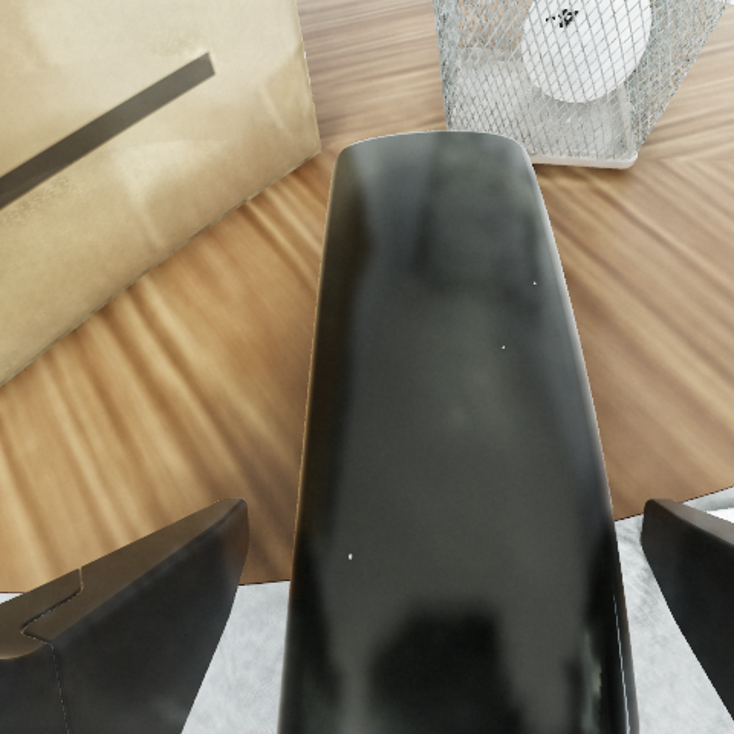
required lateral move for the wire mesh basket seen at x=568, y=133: right
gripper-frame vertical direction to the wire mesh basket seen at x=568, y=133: up
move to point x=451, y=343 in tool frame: right 3 millimeters, then up 32 millimeters, then forward 20 millimeters
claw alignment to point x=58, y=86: left 86 millimeters, then up 87 millimeters
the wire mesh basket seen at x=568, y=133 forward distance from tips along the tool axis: 117 millimeters
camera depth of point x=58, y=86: 123 millimeters
